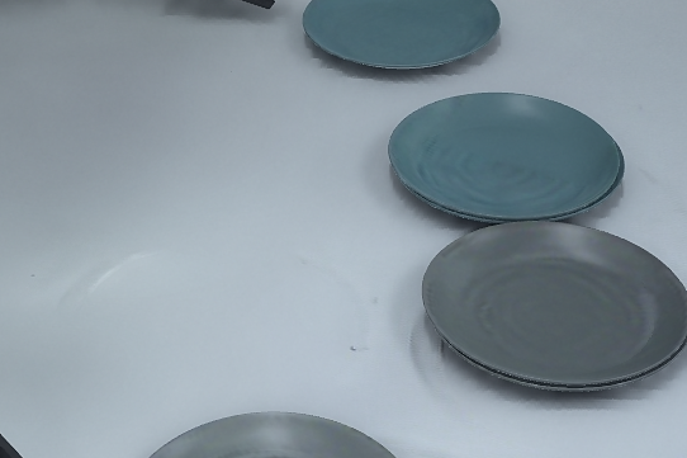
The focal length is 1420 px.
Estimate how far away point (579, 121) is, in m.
1.166
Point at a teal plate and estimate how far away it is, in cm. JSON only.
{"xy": [494, 140], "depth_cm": 116.9}
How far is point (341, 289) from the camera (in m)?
1.036
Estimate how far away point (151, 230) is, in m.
1.099
